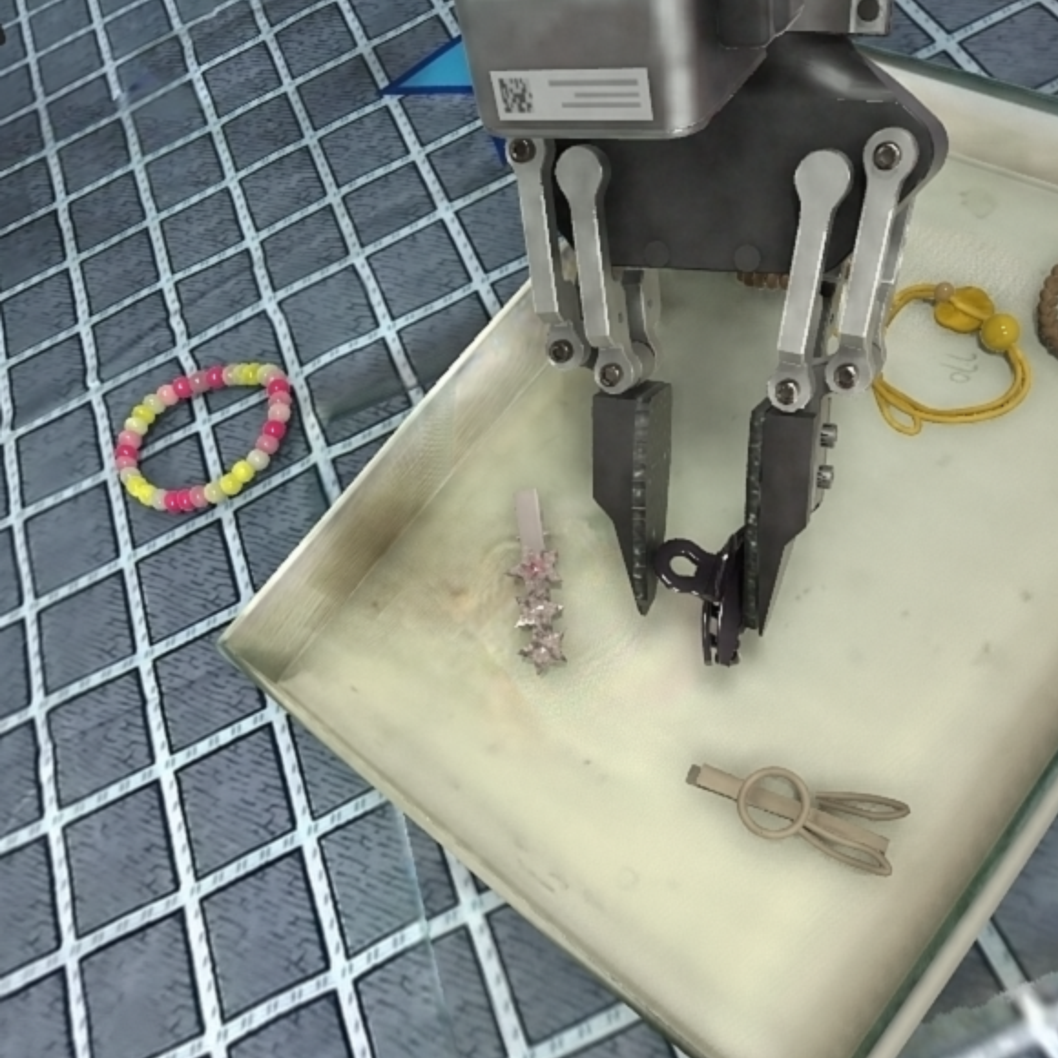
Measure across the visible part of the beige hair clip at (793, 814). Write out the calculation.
Real size ≈ 1.5 cm
Endpoints: (782, 838), (808, 787)
Size in pixels = √((808 - 782)² + (838 - 787)²) = 57 px
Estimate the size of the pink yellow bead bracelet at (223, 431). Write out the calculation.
Real size ≈ 6.9 cm
Endpoints: (117, 467), (289, 409)
Size in pixels = √((289 - 117)² + (467 - 409)²) = 182 px
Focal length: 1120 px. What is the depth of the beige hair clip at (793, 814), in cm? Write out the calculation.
Distance = focal length × real size / size in pixels = 1120 × 1.5 / 57 = 29.5 cm
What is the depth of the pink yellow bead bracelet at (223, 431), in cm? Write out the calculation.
Distance = focal length × real size / size in pixels = 1120 × 6.9 / 182 = 42.5 cm
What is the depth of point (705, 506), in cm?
34.0
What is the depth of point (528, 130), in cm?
18.8
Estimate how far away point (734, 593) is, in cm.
27.8
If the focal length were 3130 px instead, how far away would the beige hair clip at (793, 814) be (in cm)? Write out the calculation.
Distance = focal length × real size / size in pixels = 3130 × 1.5 / 57 = 82.4 cm
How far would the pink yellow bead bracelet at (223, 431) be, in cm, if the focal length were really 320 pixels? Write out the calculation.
Distance = focal length × real size / size in pixels = 320 × 6.9 / 182 = 12.1 cm
